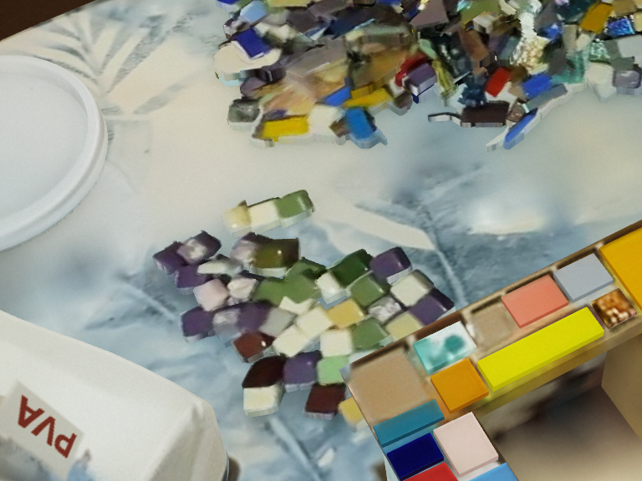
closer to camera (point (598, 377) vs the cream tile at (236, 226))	Point (598, 377)
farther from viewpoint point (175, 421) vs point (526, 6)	Point (526, 6)
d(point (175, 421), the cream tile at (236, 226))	0.145 metres
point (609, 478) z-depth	0.514 metres
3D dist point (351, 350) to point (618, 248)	0.135 metres
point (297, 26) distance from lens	0.674 metres
